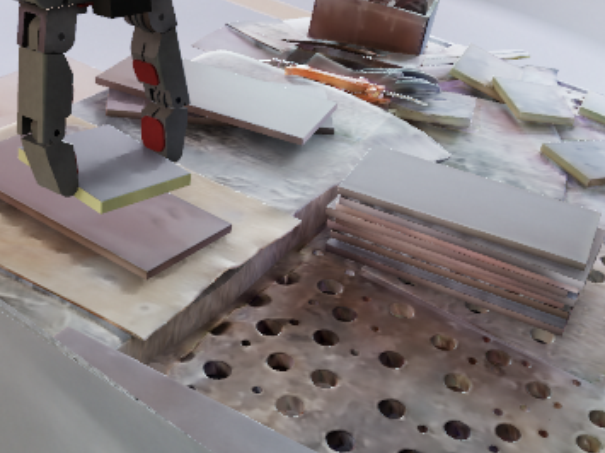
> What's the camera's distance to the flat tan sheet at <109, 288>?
909 millimeters.
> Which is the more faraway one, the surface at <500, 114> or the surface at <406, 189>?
The surface at <500, 114>.
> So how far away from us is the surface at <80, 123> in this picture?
1171 millimeters.
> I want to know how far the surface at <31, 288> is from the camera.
899 millimeters.
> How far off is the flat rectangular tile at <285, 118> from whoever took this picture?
1218 millimeters.
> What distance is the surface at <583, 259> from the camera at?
1006 millimeters.
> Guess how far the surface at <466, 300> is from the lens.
1047 millimeters.
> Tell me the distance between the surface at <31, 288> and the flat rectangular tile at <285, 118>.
429 millimeters.
